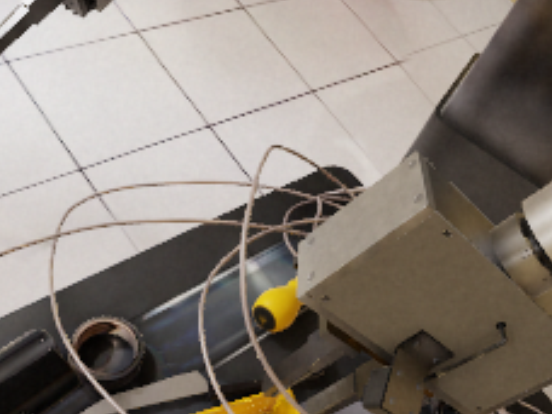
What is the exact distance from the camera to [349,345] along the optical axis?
0.344 m

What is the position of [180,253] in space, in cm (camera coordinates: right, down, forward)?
(-7.7, 4.0, 53.6)

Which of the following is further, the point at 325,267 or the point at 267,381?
the point at 267,381

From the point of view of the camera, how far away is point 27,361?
42.6 centimetres

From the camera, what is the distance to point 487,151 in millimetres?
702

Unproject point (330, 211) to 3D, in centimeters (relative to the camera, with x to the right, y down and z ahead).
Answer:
(5.2, 0.7, 60.8)

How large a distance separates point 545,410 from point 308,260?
1.105 feet

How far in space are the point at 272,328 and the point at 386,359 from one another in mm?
164

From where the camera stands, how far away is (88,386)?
0.448 m

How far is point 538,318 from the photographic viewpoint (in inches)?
12.55

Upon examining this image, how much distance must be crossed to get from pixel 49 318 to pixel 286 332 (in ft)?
0.586

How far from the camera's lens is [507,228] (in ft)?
1.031

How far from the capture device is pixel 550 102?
0.640 m

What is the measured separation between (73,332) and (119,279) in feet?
0.184

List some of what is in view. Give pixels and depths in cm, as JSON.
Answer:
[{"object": "black tape roll", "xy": [119, 376], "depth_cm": 44.1}]

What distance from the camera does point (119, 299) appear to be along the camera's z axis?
497 millimetres
